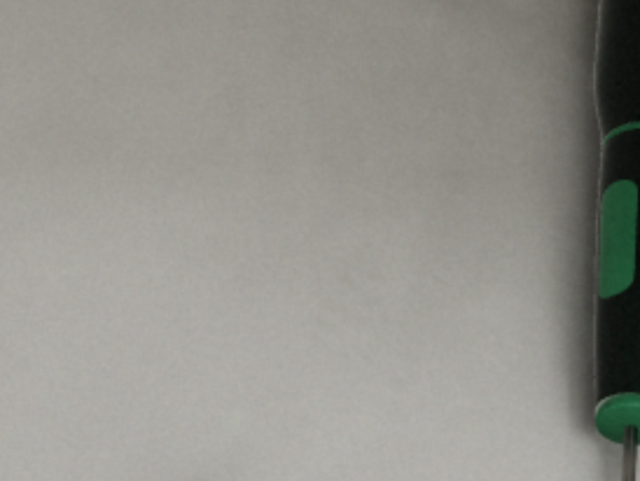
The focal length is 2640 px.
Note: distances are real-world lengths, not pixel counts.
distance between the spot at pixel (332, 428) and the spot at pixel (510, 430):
2.5 centimeters
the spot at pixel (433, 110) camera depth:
40.3 centimeters
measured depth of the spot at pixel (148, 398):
36.1 centimeters
